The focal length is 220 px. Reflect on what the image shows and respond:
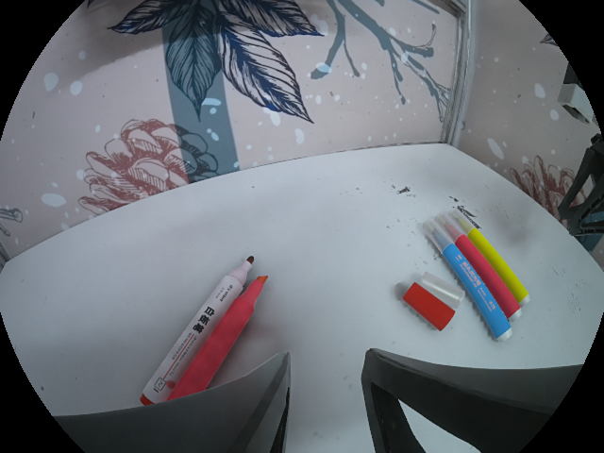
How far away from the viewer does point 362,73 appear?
32.5cm

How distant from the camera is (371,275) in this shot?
0.159 meters

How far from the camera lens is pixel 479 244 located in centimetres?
16.4

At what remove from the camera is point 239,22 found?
203 mm

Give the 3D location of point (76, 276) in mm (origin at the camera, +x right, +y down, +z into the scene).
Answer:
(-251, 56, 141)

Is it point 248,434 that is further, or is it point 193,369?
point 193,369

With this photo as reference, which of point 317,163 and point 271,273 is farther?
point 317,163

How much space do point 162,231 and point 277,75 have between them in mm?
280

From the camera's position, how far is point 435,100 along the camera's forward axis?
413 mm

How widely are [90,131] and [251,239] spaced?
31.6 centimetres

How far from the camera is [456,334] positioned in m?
0.113

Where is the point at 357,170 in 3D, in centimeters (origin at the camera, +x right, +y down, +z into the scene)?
(7.9, -8.0, 29.5)

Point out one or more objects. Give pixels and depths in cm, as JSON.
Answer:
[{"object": "blue pen", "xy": [489, 308], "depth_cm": 11.1}, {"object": "red pen cap", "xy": [415, 293], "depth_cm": 12.7}, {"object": "clear pen cap", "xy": [440, 243], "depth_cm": 16.7}]

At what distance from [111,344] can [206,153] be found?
0.287 meters

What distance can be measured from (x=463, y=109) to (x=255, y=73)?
53.8 cm

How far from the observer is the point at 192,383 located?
0.084 m

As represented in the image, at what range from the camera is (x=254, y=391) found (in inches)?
1.09

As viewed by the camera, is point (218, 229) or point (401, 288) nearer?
point (401, 288)
